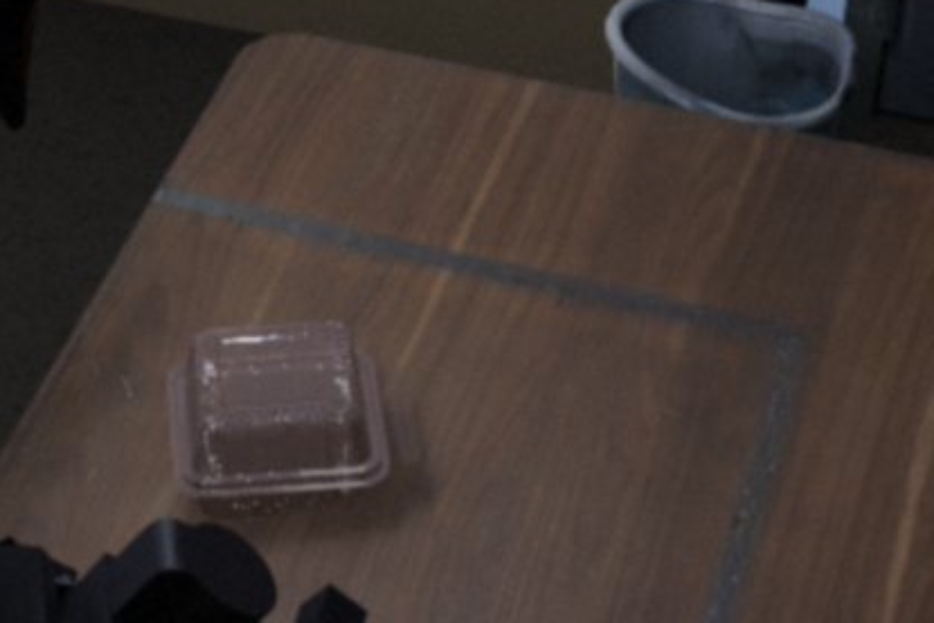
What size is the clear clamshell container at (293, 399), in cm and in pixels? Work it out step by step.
Real size ≈ 15.3 cm
Edge pixels: (168, 421), (411, 415)
Size in the image = √((411 − 168)² + (421 − 415)²) = 243 px
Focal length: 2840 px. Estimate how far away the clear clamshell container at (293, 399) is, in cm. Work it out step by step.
Distance = focal length × real size ÷ size in the image = 2840 × 15.3 ÷ 243 = 178.8 cm
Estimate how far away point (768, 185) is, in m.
2.02
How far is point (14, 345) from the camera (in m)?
3.19
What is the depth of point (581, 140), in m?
2.06
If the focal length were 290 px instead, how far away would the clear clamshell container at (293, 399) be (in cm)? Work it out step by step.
Distance = focal length × real size ÷ size in the image = 290 × 15.3 ÷ 243 = 18.3 cm
